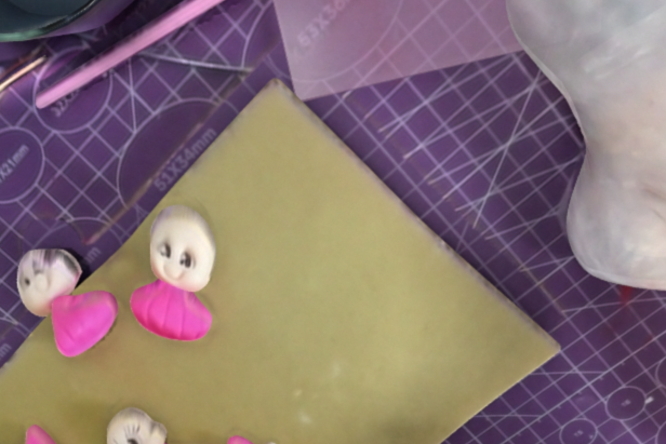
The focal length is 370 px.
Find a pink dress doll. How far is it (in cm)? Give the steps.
Pixel: (84, 323)
Opposite edges: (22, 259), (101, 338)
Span in the image = √((101 - 22)² + (338 - 259)²) = 112 px
True span ≈ 4.0 cm
Distance = focal length · true span / span in the image = 370 · 4.0 / 112 = 13.2 cm
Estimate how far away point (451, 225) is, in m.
0.138
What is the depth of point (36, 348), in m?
0.139
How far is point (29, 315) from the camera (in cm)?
14.8
